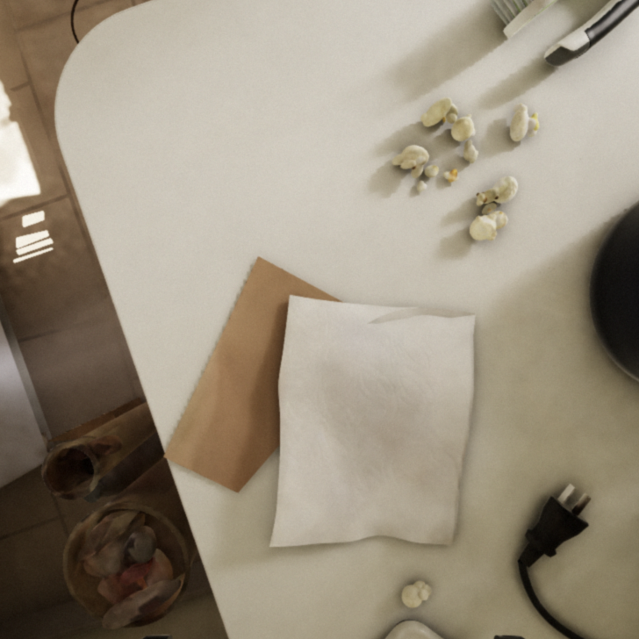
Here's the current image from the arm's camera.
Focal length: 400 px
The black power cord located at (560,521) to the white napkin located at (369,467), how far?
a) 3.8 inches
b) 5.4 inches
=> b
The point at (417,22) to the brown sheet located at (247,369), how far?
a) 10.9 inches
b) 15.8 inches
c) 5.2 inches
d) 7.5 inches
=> a
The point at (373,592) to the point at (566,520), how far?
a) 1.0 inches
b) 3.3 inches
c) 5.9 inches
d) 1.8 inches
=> c
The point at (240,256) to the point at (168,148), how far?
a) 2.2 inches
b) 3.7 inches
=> b
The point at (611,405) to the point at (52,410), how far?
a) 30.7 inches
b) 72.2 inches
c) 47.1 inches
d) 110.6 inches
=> c
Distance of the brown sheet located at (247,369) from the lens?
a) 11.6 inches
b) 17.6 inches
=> a
